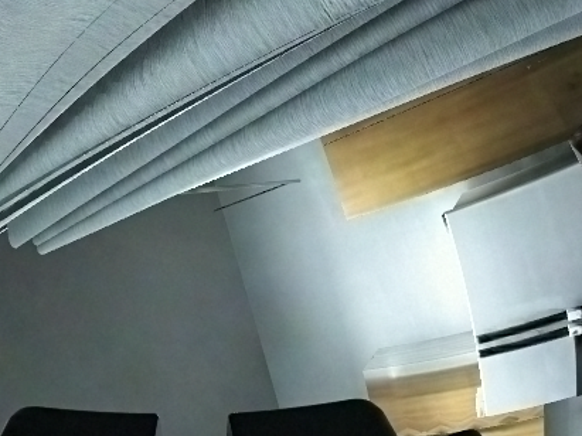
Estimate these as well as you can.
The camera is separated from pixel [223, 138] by 28 inches.
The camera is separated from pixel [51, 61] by 14 inches.
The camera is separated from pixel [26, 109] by 17 inches.
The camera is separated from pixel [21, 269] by 62 inches.
